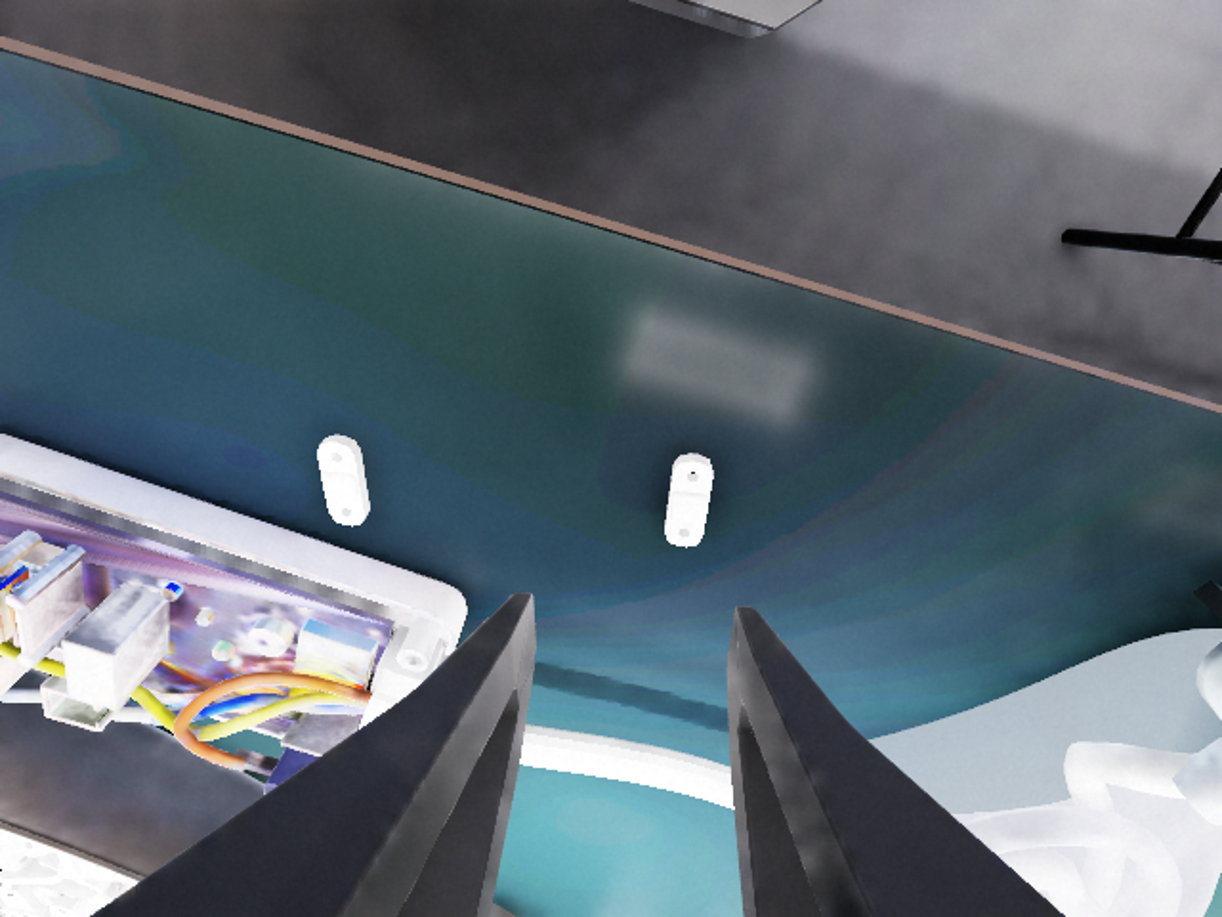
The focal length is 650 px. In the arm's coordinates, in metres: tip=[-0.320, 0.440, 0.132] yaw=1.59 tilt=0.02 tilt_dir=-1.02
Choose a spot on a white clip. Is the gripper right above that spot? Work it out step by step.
White clip: pixel (684, 512)
Spot straight below the gripper: (641, 507)
Error right in the image ≈ 0.008 m
Error up in the image ≈ 0.002 m
Image right, in the arm's axes = (cos(yaw), sin(yaw)) = (cos(1.59), sin(1.59)) = (-0.019, 1.000)
Image up, in the arm's axes = (-sin(yaw), cos(yaw)) = (-1.000, -0.019)
Move = error right · image right + error up · image up = 0.008 · (-0.019, 1.000) + 0.002 · (-1.000, -0.019) = (-0.002, 0.008) m
Goal = tip + move = (-0.320, 0.440) + (-0.002, 0.008) = (-0.322, 0.448) m
Length of the move = √((-0.002)² + 0.008²) = 0.008 m
Lined up (within 0.02 m)? 0.008 < 0.02, so yes
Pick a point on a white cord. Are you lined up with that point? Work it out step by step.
White cord: pixel (650, 768)
Spot straight below the gripper: (641, 507)
Error right in the image ≈ 0.005 m
Error up in the image ≈ -0.058 m
Image right, in the arm's axes = (cos(yaw), sin(yaw)) = (cos(1.59), sin(1.59)) = (-0.019, 1.000)
Image up, in the arm's axes = (-sin(yaw), cos(yaw)) = (-1.000, -0.019)
Move = error right · image right + error up · image up = 0.005 · (-0.019, 1.000) + (-0.058) · (-1.000, -0.019) = (0.058, 0.006) m
Goal = tip + move = (-0.320, 0.440) + (0.058, 0.006) = (-0.262, 0.446) m
Length of the move = √(0.058² + 0.006²) = 0.058 m
Lined up (within 0.02 m)? 0.058 ≥ 0.02, so no
